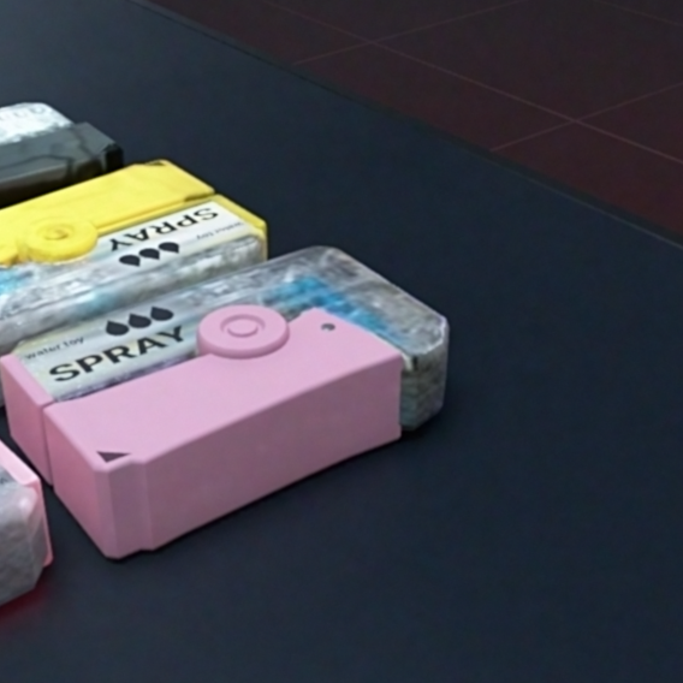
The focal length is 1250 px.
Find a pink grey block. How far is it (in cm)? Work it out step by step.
Position in the image: (105, 397)
Edges: (33, 462), (448, 327)
Apparent size = sqrt((448 - 33)^2 + (462 - 327)^2) = 436 px
Physical size ≈ 9.4 cm
Depth = focal length * physical size / apparent size = 1250 * 9.4 / 436 = 26.9 cm
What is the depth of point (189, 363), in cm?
26.4
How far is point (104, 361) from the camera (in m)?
0.268
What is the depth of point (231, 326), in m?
0.273
